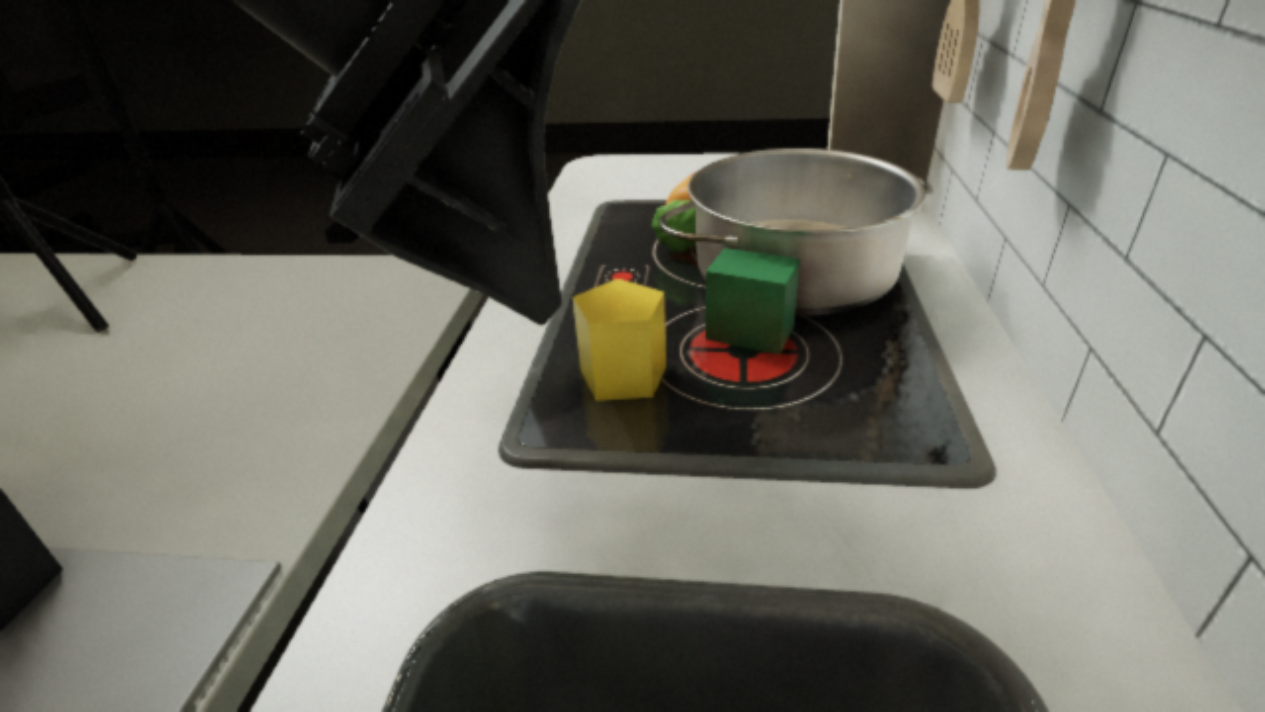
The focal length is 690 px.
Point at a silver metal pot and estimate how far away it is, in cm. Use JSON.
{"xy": [821, 218], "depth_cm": 42.8}
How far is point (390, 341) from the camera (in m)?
0.601
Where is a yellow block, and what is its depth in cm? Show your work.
Location: (609, 343)
Endpoints: (617, 279), (625, 399)
Apparent size = √((625 − 617)² + (399 − 279)²) = 120 px
True size ≈ 5.4 cm
Distance from the camera = focal length × true size / apparent size = 690 × 5.4 / 120 = 31.1 cm
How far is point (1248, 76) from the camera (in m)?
0.188
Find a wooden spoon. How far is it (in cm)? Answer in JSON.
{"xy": [1020, 135], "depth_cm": 26.8}
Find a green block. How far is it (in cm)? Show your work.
Location: (754, 287)
Endpoints: (743, 346), (756, 253)
Apparent size = √((756 − 743)² + (346 − 253)²) = 94 px
True size ≈ 4.4 cm
Distance from the camera = focal length × true size / apparent size = 690 × 4.4 / 94 = 32.3 cm
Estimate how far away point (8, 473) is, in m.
0.480
